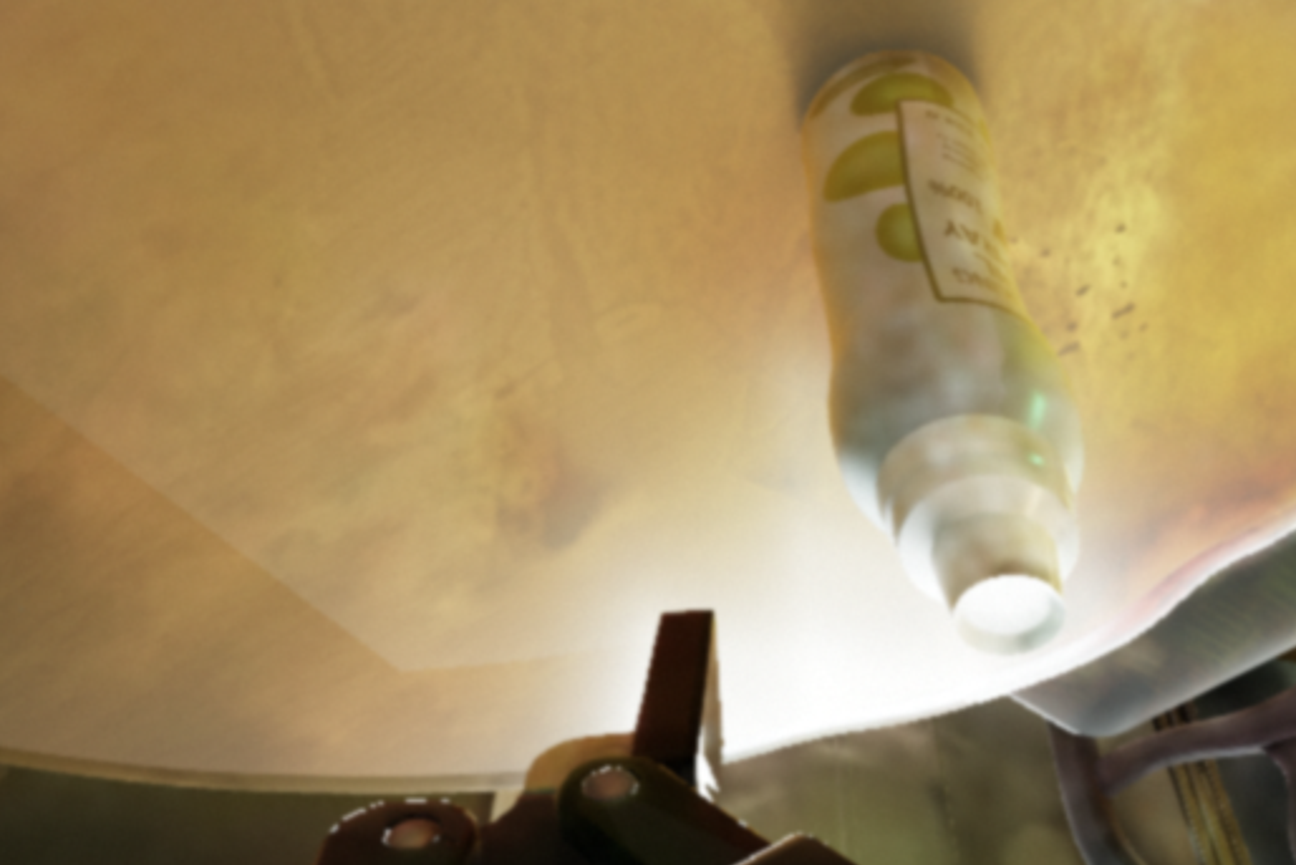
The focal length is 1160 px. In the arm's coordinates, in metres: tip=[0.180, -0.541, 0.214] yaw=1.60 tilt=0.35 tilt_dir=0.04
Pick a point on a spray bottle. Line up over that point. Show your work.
Spray bottle: pixel (896, 238)
Spot straight below the gripper: (877, 42)
Offset right in the picture ≈ -0.005 m
Offset up in the picture ≈ -0.003 m
Picture right, in the arm's axes = (cos(yaw), sin(yaw)) = (cos(1.60), sin(1.60)) = (-0.029, 1.000)
Picture up, in the arm's axes = (-sin(yaw), cos(yaw)) = (-1.000, -0.029)
Move = offset right × picture right + offset up × picture up = -0.005 × (-0.029, 1.000) + (-0.003) × (-1.000, -0.029) = (0.003, -0.005) m
Goal = tip + move = (0.180, -0.541) + (0.003, -0.005) = (0.183, -0.546) m
Distance to move = √(0.003² + (-0.005)²) = 0.006 m
Lined up before the move (within 0.02 m)? 0.006 < 0.02, so yes
